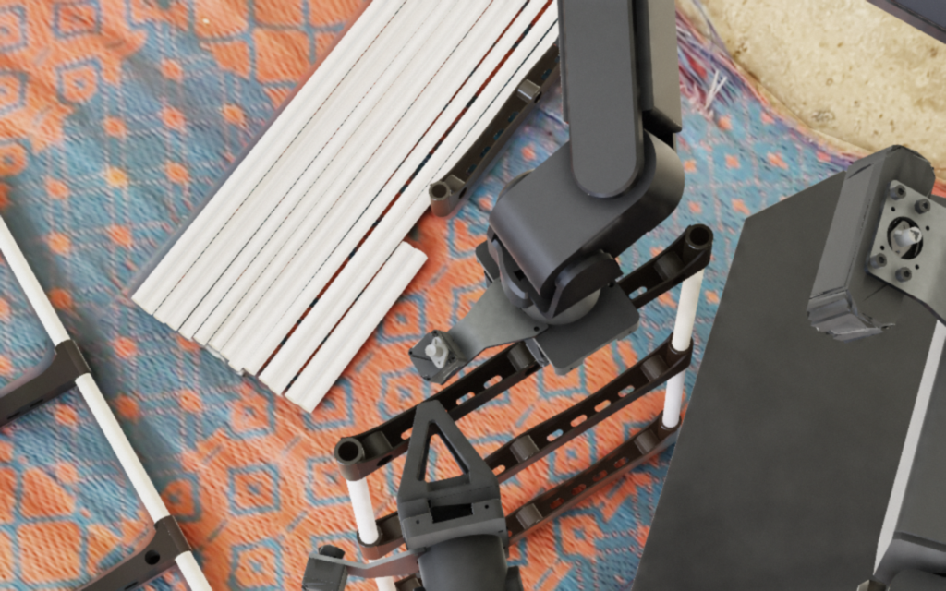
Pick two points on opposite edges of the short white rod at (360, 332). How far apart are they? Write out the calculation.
Actual size ≈ 17.8 cm
Endpoints: (303, 408), (422, 252)
Size in pixels = sqrt((422 - 303)^2 + (408 - 252)^2) = 196 px
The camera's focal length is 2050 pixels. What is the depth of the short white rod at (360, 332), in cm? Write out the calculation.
Depth = focal length * actual size / size in pixels = 2050 * 17.8 / 196 = 186.2 cm
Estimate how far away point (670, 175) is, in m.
1.219
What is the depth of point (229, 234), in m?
1.862
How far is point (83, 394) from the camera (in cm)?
180.8
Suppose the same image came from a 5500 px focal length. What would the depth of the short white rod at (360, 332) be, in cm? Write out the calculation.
Depth = focal length * actual size / size in pixels = 5500 * 17.8 / 196 = 499.5 cm
